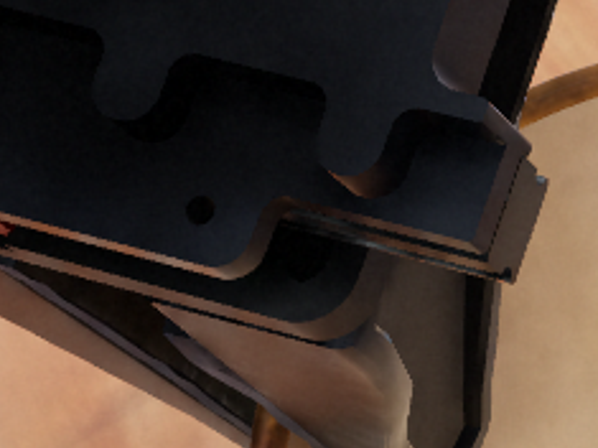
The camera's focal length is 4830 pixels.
What's the camera's distance to the point at [189, 403]? Measure in millimetres. Leave out the unit.
445

What's the straight distance from the point at [189, 403] over to the point at [181, 243]? Measure in millimetres. Leave out the unit.
71

Is the point at [108, 378] nearer the camera than the point at [456, 136], or is it the reverse?
point at [456, 136]

Camera-to-point at [181, 243] range? Measure in millimetres. Leave out the unit.
376

